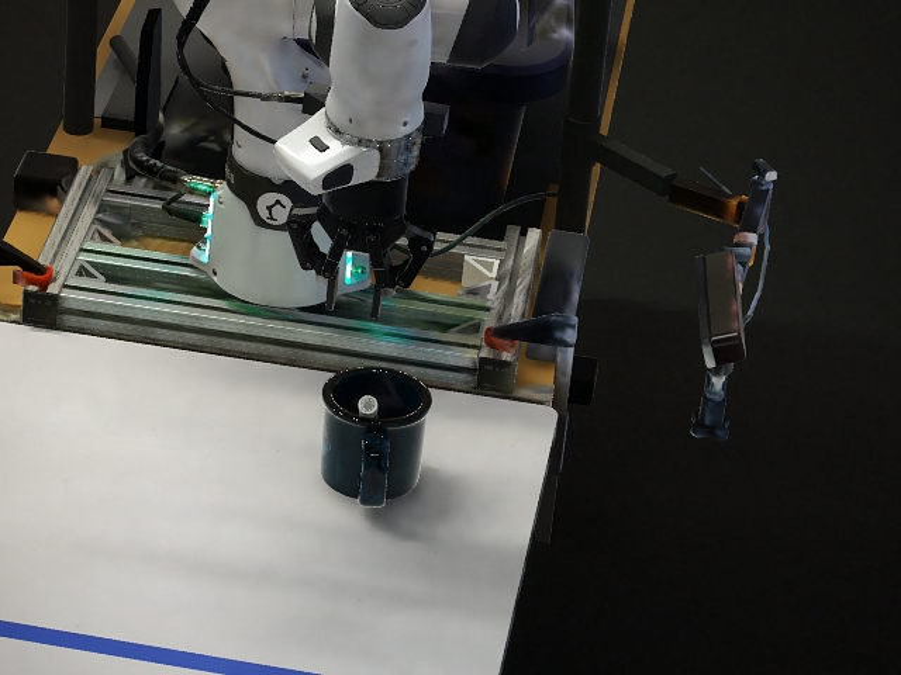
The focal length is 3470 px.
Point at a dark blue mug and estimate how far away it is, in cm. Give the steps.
Position in the image: (368, 454)
Opposite edges: (322, 435), (424, 438)
Size in pixels = sqrt((424 - 322)^2 + (438 - 435)^2) = 102 px
Actual size: about 9.8 cm
Depth = focal length * actual size / size in pixels = 3470 * 9.8 / 102 = 333.4 cm
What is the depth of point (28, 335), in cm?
353.4
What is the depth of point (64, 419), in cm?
340.6
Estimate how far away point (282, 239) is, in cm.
348.5
